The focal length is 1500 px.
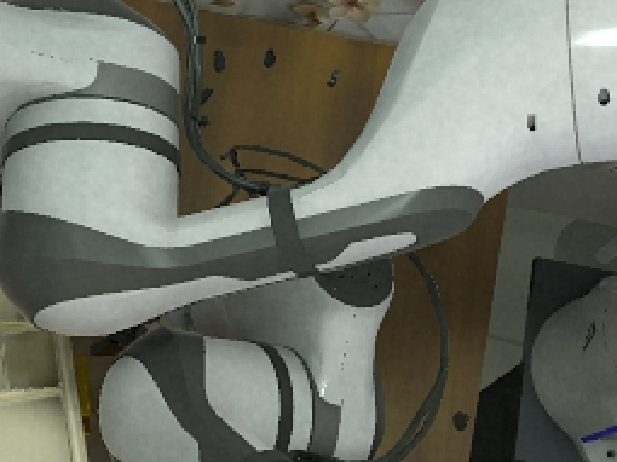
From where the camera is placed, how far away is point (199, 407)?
85.6 cm

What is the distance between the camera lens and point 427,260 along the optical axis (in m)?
1.45

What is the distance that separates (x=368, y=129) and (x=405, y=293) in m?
0.69

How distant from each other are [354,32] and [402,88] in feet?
2.54

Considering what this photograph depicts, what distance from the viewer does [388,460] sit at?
0.94m

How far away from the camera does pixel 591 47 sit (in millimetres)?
721

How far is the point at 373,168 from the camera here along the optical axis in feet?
2.44

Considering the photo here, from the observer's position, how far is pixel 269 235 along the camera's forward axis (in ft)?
2.47

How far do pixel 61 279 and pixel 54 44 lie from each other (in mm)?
123

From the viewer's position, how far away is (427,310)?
1.43m

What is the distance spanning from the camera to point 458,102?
2.413ft

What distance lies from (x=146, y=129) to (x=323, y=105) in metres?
0.70

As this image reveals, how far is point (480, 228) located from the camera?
1.47m

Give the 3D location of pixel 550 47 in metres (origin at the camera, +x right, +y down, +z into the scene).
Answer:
(0.113, -0.086, 0.725)

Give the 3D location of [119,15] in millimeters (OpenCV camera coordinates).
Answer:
(-101, -116, 805)

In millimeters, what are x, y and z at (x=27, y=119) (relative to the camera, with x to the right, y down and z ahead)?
(-149, -59, 790)

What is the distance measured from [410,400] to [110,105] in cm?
68.8
